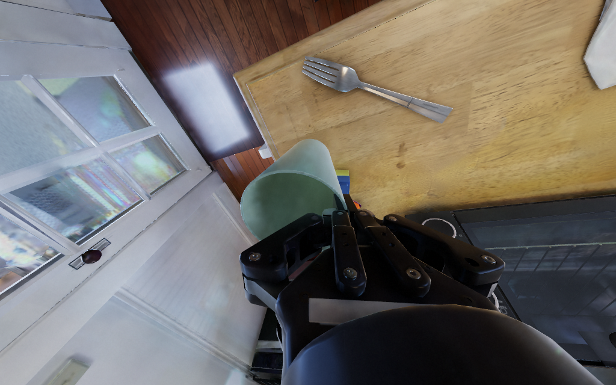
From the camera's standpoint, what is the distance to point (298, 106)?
10.39 inches

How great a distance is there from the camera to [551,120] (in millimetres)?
232

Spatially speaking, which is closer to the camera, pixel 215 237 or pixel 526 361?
pixel 526 361

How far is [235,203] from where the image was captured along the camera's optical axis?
1610 millimetres

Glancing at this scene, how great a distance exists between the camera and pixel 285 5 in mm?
866

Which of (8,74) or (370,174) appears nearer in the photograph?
(370,174)

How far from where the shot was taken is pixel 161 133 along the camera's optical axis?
44.45 inches

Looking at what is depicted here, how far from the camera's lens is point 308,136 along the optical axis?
0.287 meters

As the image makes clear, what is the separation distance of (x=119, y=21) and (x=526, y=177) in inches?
70.08

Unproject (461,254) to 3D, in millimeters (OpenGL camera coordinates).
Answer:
(75, -30, -89)

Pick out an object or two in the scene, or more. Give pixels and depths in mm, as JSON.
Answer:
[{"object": "silver fork", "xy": [348, 80], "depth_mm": 224}]

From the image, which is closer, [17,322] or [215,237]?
[17,322]

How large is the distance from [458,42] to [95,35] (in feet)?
5.049

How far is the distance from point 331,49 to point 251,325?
1.872 metres

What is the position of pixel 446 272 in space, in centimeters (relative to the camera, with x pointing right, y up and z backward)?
(7.0, -4.0, -9.3)

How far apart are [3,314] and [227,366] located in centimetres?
113.6

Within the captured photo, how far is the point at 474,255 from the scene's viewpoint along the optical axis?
0.291ft

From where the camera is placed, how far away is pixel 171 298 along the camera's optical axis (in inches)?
39.25
